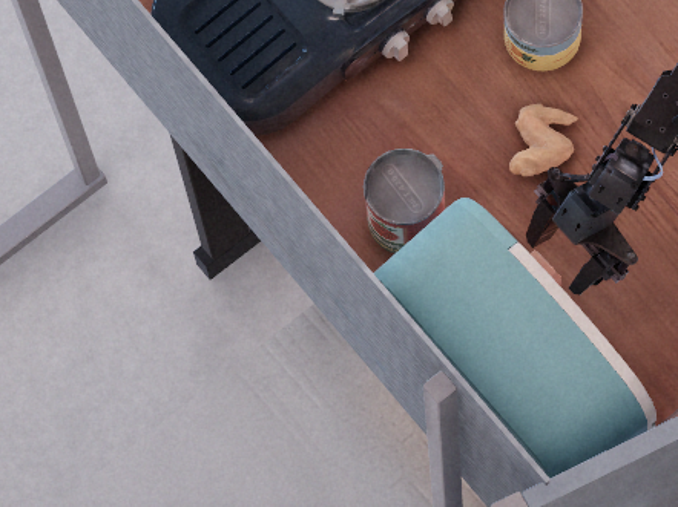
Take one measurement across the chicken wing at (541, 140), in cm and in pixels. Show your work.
True span ≈ 4.2 cm
Endpoints: (523, 138), (573, 146)
Apparent span = √((573 - 523)² + (146 - 138)²) = 51 px
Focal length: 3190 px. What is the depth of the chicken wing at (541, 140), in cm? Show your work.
Depth = focal length × true span / apparent span = 3190 × 4.2 / 51 = 262.7 cm
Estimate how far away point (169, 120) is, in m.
2.738
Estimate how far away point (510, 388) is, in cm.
243.1
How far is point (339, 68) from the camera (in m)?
2.654
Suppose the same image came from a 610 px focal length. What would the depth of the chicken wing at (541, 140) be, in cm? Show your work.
Depth = focal length × true span / apparent span = 610 × 4.2 / 51 = 50.2 cm
